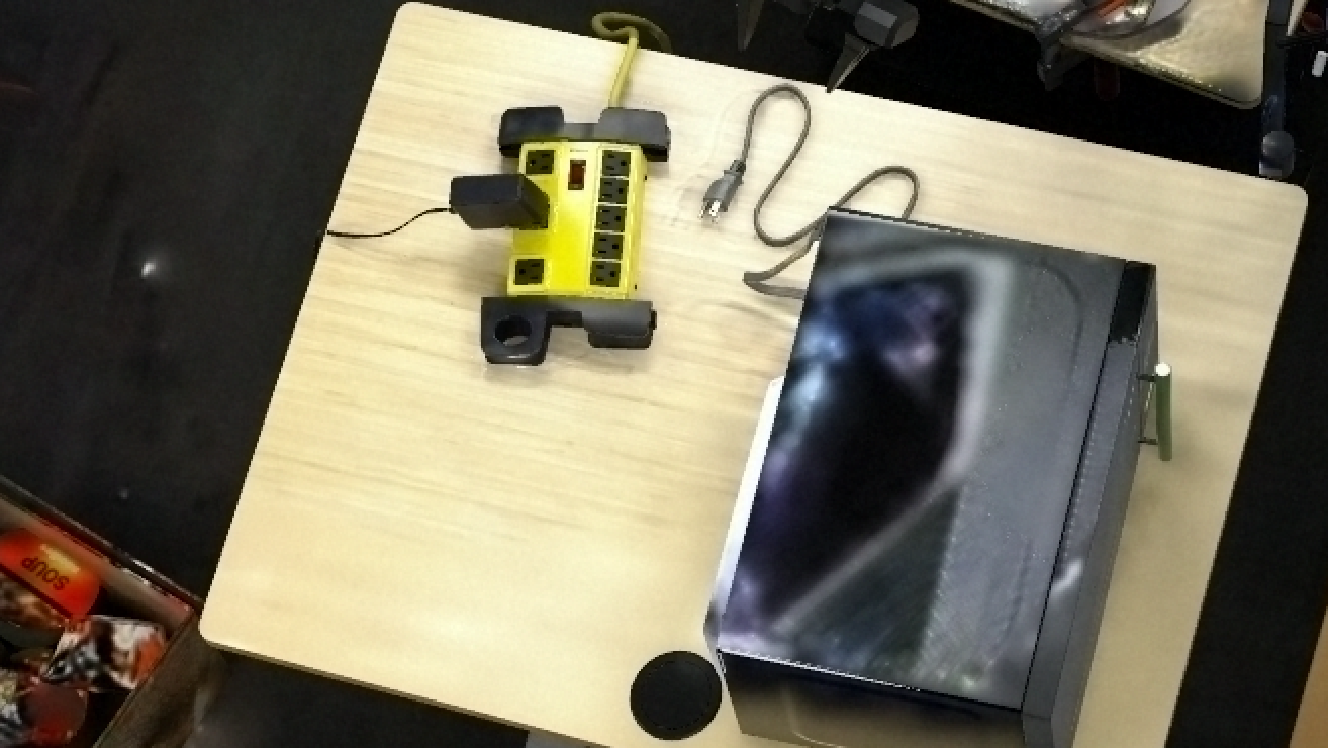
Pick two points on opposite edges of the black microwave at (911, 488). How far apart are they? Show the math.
True span: about 34.2 cm
Endpoints: (752, 446), (1119, 544)
Span in the image = sqrt((1119 - 752)^2 + (544 - 446)^2) = 380 px
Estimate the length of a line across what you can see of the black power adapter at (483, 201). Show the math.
True span: about 9.7 cm
Endpoints: (448, 201), (549, 201)
Span in the image = 549 - 448 = 101 px
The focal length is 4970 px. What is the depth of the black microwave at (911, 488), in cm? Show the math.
Distance = focal length * true span / span in the image = 4970 * 34.2 / 380 = 447.3 cm
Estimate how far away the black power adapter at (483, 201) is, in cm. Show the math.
Distance = focal length * true span / span in the image = 4970 * 9.7 / 101 = 477.3 cm
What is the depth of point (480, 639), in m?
4.612
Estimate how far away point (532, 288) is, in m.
4.686
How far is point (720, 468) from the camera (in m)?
4.642
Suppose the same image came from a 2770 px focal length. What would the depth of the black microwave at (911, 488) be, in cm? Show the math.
Distance = focal length * true span / span in the image = 2770 * 34.2 / 380 = 249.3 cm
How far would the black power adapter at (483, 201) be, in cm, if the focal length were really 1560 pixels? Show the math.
Distance = focal length * true span / span in the image = 1560 * 9.7 / 101 = 149.8 cm
